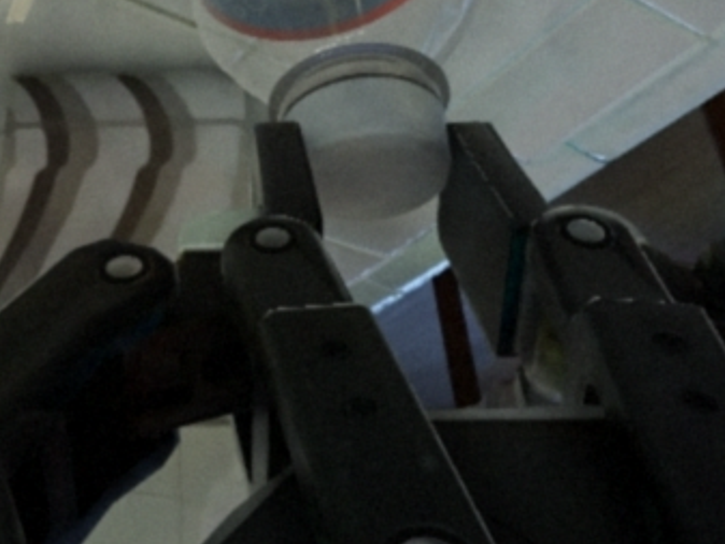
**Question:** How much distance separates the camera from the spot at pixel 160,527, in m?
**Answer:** 0.612 m

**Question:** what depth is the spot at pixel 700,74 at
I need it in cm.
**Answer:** 51.4 cm

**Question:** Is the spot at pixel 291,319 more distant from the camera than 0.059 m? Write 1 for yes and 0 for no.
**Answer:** 1

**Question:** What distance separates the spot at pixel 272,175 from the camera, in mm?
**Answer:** 147 mm

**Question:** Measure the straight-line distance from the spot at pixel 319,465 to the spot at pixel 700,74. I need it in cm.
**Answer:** 47.2 cm

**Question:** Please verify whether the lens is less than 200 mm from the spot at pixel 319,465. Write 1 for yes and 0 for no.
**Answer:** 1

